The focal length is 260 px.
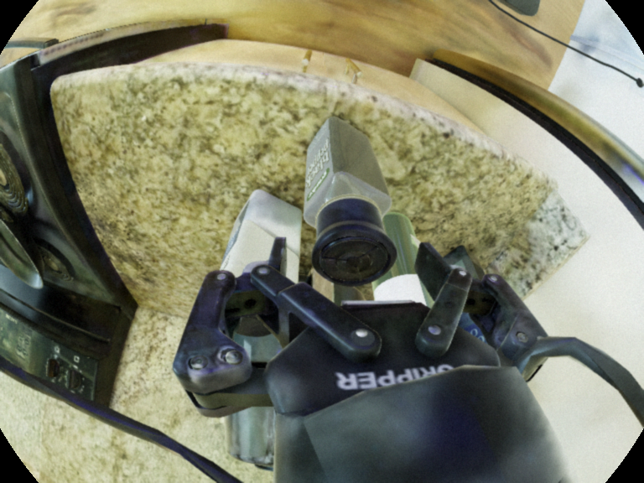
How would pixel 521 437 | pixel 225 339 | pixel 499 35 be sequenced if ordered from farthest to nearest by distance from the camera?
pixel 499 35, pixel 225 339, pixel 521 437

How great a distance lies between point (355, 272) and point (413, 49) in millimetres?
1160

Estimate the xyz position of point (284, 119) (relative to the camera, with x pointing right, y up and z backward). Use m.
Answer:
(-0.040, 0.131, -0.252)

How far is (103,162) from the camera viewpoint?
0.868ft

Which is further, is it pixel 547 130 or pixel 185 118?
pixel 547 130

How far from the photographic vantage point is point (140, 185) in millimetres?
302

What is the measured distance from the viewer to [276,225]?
0.29 m

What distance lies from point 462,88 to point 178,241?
32.62 inches

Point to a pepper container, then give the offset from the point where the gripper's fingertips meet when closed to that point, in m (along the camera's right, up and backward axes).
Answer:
[334,194], offset (-0.012, 0.033, -0.001)

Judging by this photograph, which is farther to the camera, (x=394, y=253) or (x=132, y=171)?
(x=132, y=171)

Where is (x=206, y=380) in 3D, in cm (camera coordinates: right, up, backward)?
(-3.3, -3.9, -6.0)

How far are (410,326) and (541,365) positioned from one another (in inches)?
2.57

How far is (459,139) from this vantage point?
264 mm

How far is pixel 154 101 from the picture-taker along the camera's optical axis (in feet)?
0.72

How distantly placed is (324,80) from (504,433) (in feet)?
0.94

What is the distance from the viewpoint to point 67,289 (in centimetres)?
44.9

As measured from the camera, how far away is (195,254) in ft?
1.36

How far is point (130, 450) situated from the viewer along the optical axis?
0.33m
